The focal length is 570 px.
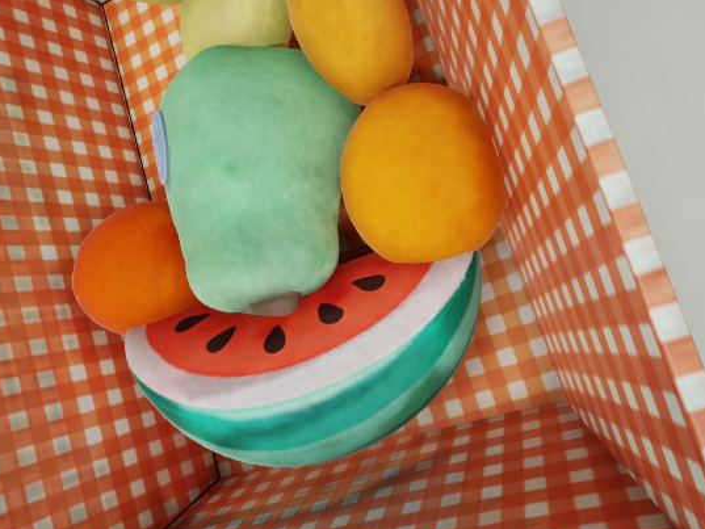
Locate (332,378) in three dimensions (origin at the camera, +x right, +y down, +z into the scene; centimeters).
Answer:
(-0.5, 2.9, 14.3)

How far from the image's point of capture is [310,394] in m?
0.144

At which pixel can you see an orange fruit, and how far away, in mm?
(452, 190), 147 mm

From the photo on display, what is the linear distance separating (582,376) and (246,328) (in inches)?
3.51

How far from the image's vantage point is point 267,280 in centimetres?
15.5

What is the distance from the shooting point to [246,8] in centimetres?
17.4

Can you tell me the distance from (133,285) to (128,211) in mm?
28

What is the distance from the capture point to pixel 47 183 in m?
0.202

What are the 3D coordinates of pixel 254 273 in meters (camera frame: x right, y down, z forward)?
(-0.027, 0.003, 0.153)

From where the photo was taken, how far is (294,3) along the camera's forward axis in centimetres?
15.8

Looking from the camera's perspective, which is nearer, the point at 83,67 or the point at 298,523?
the point at 298,523

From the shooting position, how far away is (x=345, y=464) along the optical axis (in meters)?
0.192

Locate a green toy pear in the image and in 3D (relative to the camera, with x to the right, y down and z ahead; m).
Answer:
(259, 242), at (-0.025, -0.006, 0.154)

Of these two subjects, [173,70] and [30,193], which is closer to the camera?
[30,193]

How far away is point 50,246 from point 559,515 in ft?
0.576

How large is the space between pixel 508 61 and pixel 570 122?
2.9cm

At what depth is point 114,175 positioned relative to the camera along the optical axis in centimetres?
22.8

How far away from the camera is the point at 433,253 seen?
155 mm

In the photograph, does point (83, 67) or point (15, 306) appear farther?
point (83, 67)
